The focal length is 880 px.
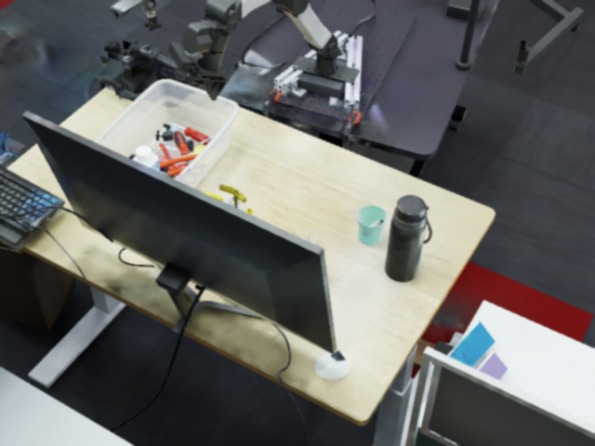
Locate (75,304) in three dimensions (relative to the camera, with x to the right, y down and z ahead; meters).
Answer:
(-0.780, 0.286, 3.095)

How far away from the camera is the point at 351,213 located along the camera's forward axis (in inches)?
91.40

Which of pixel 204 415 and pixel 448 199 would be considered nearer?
pixel 448 199

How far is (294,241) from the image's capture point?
1.591 meters

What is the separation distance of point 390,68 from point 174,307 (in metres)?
1.139

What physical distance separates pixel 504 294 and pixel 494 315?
964 mm

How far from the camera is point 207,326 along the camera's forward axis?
2.060 m

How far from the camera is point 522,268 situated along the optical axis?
127.63 inches

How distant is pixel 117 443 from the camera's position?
1.853m

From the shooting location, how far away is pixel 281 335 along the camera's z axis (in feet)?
6.710

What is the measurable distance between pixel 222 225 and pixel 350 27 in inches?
56.47

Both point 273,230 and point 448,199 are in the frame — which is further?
point 448,199

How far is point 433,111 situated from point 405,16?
47.5 cm

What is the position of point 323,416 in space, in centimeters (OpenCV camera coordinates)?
(8.4, 61.6, 280.0)

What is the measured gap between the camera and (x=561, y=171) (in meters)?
3.604

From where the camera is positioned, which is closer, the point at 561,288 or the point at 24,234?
the point at 24,234

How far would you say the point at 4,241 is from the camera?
2.211 m
